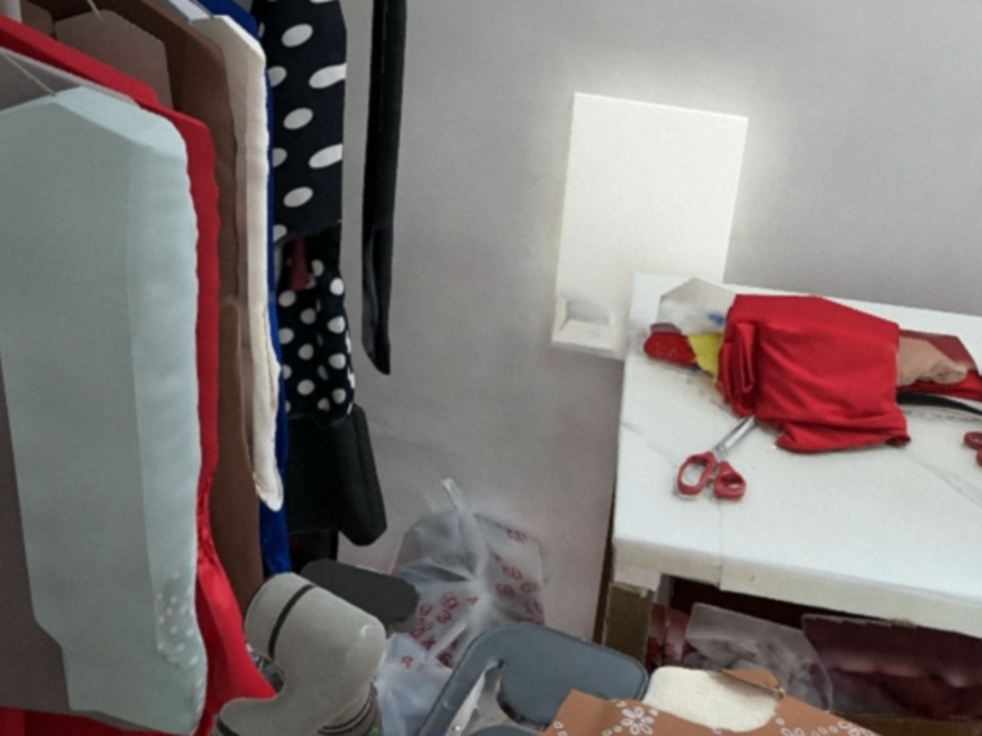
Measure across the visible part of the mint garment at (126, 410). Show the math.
Actual span ≈ 15.5 cm
Opposite edges: (9, 416), (196, 408)
Span in the image = √((196 - 9)² + (416 - 408)²) = 187 px
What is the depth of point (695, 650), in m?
1.523
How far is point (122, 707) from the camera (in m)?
1.103
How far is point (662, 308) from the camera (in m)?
1.766
